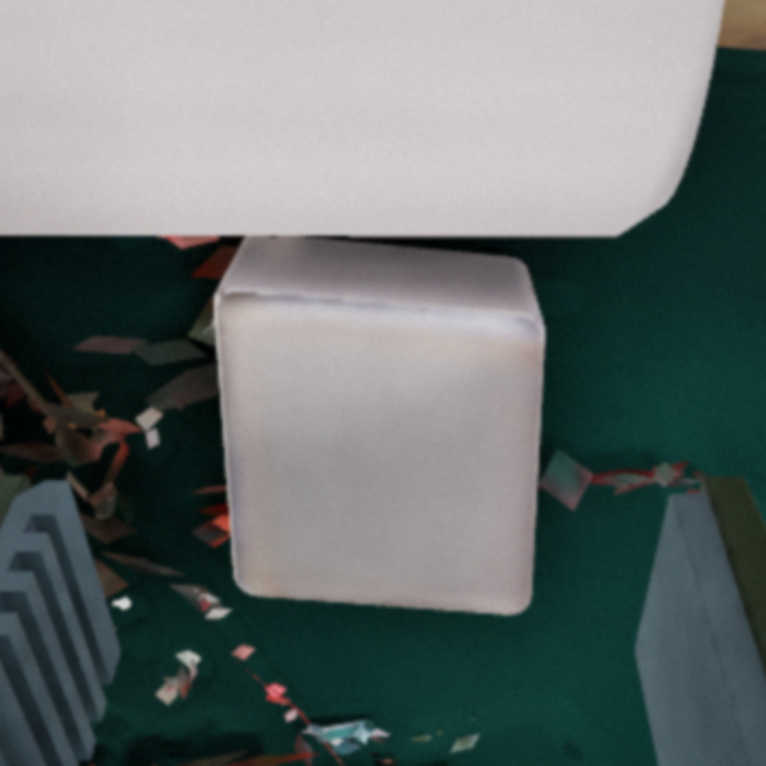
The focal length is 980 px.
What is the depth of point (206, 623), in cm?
15.7
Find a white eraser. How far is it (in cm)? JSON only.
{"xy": [385, 376], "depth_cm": 11.3}
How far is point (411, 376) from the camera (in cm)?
11.3
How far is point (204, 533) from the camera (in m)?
0.145
